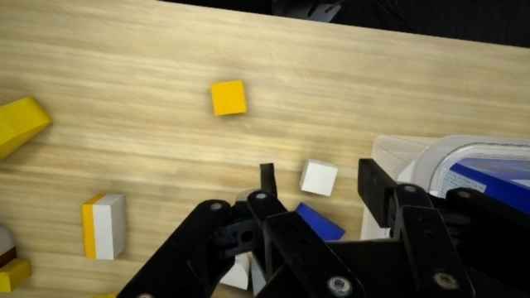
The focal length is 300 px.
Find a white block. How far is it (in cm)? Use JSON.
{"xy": [315, 172], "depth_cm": 31.7}
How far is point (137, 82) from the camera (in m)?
0.320
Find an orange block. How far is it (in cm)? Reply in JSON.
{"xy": [231, 96], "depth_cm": 29.9}
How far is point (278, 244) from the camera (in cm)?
9.0
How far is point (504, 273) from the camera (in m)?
0.101
